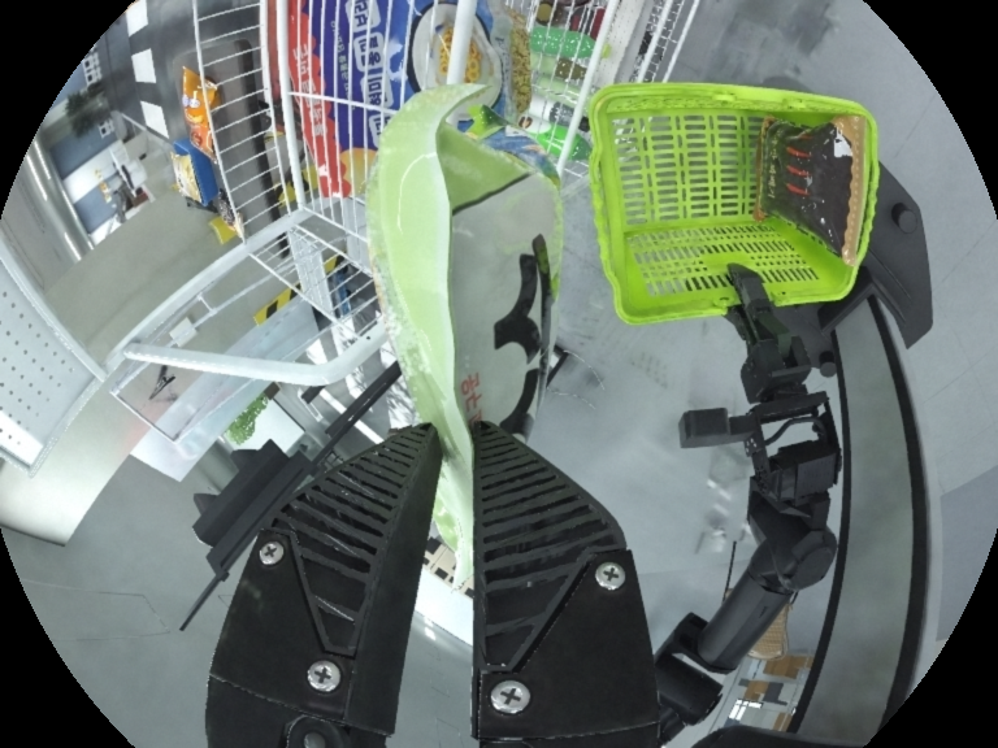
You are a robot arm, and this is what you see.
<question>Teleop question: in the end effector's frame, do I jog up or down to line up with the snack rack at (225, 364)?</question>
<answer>down</answer>
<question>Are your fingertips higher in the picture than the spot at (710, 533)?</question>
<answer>yes</answer>
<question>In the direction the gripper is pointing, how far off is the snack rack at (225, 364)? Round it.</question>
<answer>about 17 cm</answer>
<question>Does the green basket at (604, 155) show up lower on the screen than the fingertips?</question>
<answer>no</answer>
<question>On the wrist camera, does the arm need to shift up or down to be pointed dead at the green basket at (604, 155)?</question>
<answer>up</answer>
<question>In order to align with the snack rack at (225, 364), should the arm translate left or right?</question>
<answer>left</answer>
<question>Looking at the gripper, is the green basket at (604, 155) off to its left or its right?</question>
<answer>right</answer>
